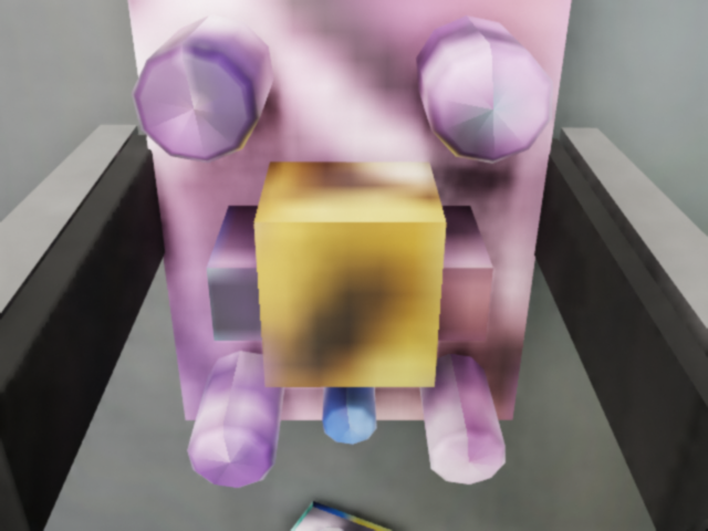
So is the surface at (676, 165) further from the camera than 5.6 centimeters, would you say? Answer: Yes
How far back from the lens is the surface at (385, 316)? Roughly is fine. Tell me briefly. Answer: The depth of the surface at (385, 316) is 7 centimeters.
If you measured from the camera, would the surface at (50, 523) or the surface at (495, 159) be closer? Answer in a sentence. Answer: From the camera's viewpoint, the closer of the surface at (50, 523) and the surface at (495, 159) is the surface at (495, 159).
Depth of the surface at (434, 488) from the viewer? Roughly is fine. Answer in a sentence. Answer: Relative to the camera, the surface at (434, 488) sits at a depth of 15 centimeters.
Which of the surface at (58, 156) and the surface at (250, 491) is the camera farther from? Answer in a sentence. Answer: Out of the surface at (58, 156) and the surface at (250, 491), the one further from the camera is the surface at (250, 491).
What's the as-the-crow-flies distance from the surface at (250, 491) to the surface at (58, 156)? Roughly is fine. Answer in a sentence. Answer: In the real scene, the surface at (250, 491) and the surface at (58, 156) are separated by 8 centimeters, point to point.
